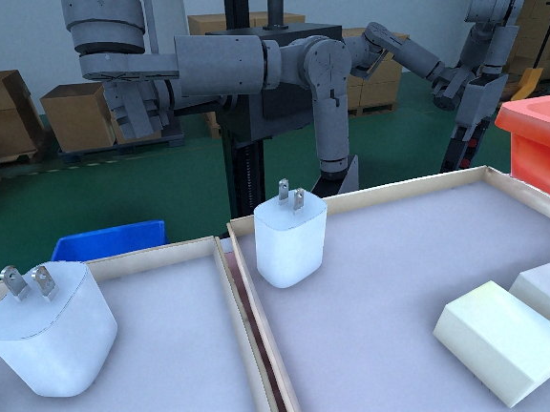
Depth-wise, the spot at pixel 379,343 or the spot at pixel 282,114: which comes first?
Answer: spot at pixel 379,343
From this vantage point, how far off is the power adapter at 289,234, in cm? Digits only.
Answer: 16.6
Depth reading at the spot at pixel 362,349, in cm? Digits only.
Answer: 15.8
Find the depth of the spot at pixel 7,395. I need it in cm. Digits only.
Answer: 14.0
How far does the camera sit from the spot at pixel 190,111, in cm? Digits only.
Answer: 74.7
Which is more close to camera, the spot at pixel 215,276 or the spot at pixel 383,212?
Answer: spot at pixel 215,276
